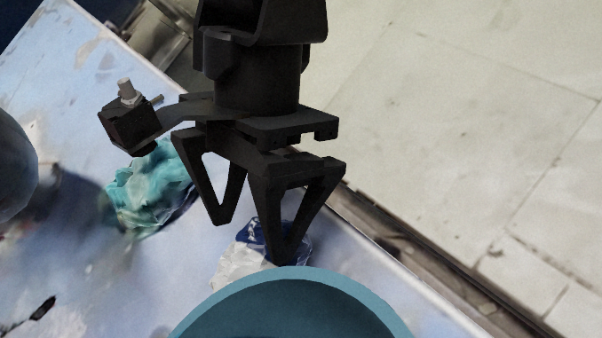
The photo places the point at (299, 279) at a depth of 36.6 cm.
Seen from the camera, the point at (280, 59) lies at a depth of 39.6 cm.
The 3D distance between the point at (299, 279) and the point at (299, 55) comes to 14.3 cm.
In camera coordinates, the point at (281, 70) has a depth of 39.9 cm.
From the point at (122, 208) to the point at (247, 2) it is 29.4 cm.
The front-to-back separation from the point at (343, 166) back to the point at (122, 208) is 18.4 cm.
The camera is separated from the point at (247, 2) by 37.4 cm.
